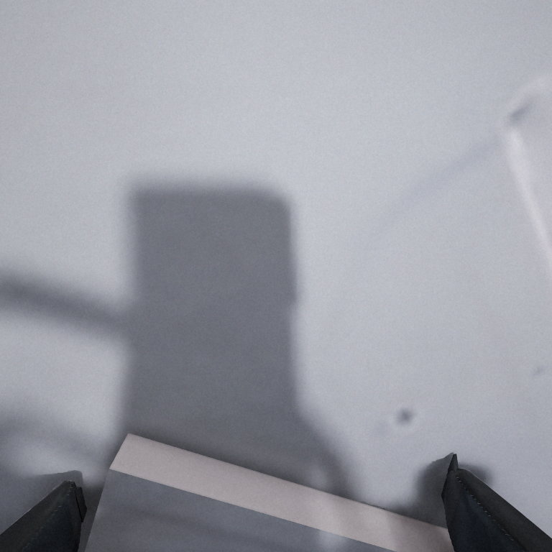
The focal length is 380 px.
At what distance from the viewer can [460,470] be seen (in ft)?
0.301

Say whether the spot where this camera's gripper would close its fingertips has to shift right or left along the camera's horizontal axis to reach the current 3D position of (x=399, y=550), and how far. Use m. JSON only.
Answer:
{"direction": "right", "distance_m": 0.031}

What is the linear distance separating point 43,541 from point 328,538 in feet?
0.196

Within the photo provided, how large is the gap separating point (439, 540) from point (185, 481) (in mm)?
67

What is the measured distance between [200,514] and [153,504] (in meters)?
0.010

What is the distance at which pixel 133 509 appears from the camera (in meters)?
0.082

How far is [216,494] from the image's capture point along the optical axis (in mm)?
84

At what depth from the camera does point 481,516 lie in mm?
80

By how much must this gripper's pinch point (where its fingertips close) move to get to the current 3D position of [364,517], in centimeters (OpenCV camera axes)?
(2.4, 0.6, 0.0)

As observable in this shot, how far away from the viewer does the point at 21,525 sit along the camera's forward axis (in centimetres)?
7.5

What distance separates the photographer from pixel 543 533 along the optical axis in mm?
71

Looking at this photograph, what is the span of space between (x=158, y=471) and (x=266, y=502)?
26 millimetres

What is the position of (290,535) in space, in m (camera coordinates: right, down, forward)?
(0.003, 0.058, 0.085)

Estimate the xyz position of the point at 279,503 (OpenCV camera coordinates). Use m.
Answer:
(0.001, 0.053, 0.088)

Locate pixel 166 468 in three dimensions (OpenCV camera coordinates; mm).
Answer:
(-25, 44, 86)

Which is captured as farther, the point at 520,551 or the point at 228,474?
the point at 228,474

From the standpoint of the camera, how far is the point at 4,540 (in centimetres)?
7.1

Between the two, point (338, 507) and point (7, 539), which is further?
point (338, 507)

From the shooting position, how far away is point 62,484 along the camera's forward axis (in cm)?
8.8

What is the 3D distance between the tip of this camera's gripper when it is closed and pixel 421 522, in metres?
0.043

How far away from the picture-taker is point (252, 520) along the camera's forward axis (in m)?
0.084

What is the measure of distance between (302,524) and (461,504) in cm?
3.7

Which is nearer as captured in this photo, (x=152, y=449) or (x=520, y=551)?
(x=520, y=551)
